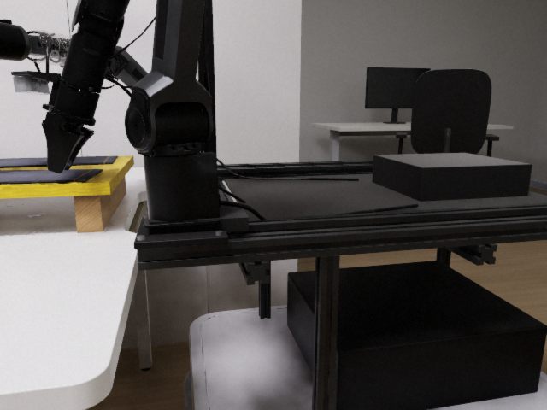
- What is the depth value of the yellow wooden platform seen at column 97, row 213? A rough figure will do. Tell me briefly.
- Looks like 71 centimeters.
- How far is the trousers seen at column 74, row 174 to the yellow wooden platform seen at column 97, row 213? A rough figure will do. Tell me briefly.
- Close to 8 centimeters.
- Which is the more faraway one, the spot at column 77, row 20 or the trousers seen at column 74, row 174? Tell me briefly.
- The trousers seen at column 74, row 174 is further.
- What is the distance between the camera and the spot at column 414, row 362? A rough figure will do. Tell me briefly.
- Around 85 centimeters.
- What's the camera depth reading for the spot at column 380, row 282? A rough figure will do. Tell me briefly.
- It's 112 centimeters away.
- Which one is more in the foreground, the spot at column 79, row 121 or the spot at column 225, row 295? Tell me briefly.
- The spot at column 79, row 121.
